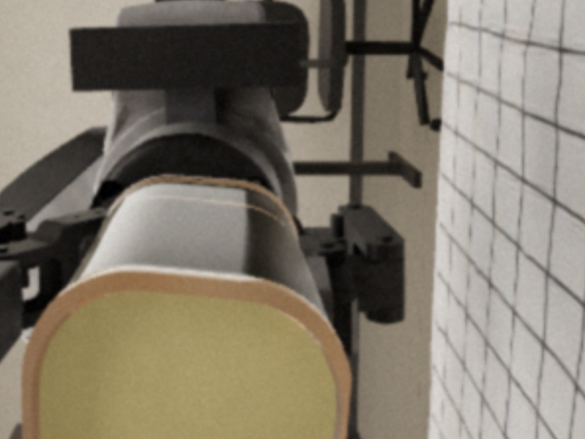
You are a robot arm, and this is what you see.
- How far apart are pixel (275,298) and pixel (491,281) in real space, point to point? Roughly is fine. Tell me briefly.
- Approximately 18 inches.
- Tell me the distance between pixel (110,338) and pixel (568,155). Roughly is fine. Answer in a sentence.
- That's roughly 14 inches.
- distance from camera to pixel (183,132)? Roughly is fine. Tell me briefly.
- 14 inches, roughly.
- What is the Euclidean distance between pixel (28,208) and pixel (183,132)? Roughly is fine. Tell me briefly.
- Straight line: 6 inches.
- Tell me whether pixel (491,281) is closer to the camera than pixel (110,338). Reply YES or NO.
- NO
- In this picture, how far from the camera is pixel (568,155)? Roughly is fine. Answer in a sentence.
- The depth is 18 inches.
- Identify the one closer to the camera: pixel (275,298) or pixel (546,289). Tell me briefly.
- Should be pixel (275,298).
